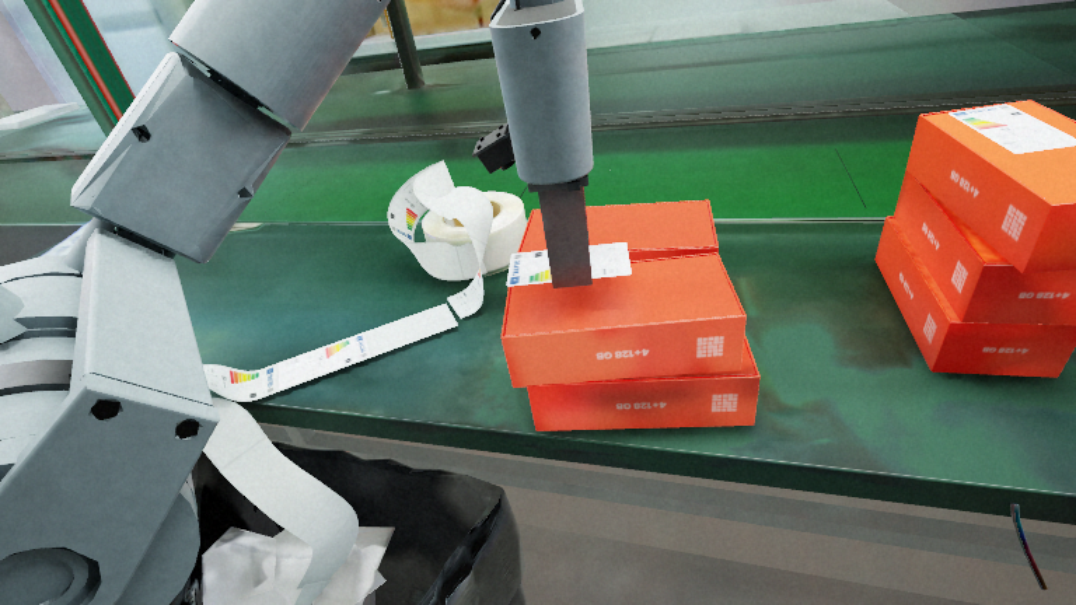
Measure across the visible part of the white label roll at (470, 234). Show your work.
Physical size ≈ 15.9 cm
Edges: (420, 170), (500, 271)
Size in pixels = √((500 − 420)² + (271 − 170)²) = 129 px
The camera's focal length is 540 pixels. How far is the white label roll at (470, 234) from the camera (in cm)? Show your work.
Distance = focal length × physical size ÷ size in pixels = 540 × 15.9 ÷ 129 = 66.6 cm
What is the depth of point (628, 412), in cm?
44.4
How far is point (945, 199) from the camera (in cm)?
46.2
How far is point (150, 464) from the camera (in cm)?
12.3
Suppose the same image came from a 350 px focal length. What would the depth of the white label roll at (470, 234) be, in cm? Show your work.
Distance = focal length × physical size ÷ size in pixels = 350 × 15.9 ÷ 129 = 43.1 cm
